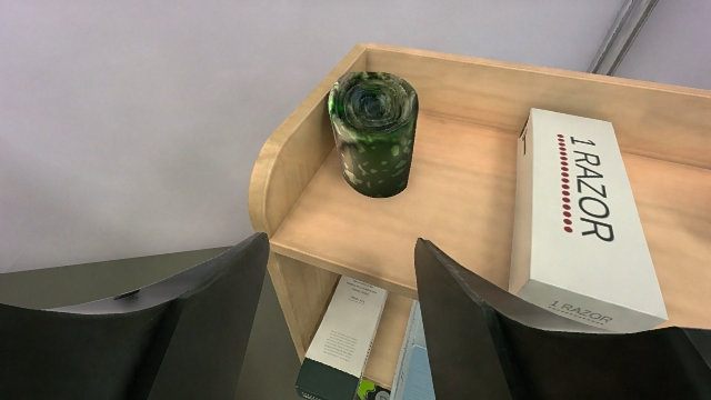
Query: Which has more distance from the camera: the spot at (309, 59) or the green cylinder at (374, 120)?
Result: spot at (309, 59)
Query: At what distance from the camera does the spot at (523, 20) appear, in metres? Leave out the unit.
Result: 0.461
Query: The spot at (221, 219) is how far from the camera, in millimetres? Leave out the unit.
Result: 662
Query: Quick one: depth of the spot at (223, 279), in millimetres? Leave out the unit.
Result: 99
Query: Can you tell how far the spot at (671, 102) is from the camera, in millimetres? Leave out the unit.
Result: 239
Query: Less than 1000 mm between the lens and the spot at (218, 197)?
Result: Yes
